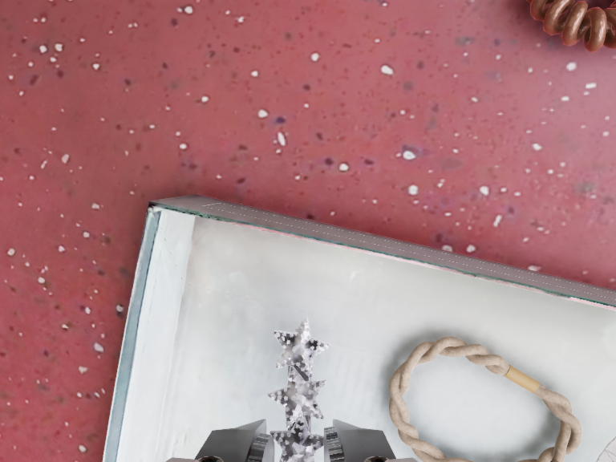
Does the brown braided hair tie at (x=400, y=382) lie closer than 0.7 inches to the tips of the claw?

No

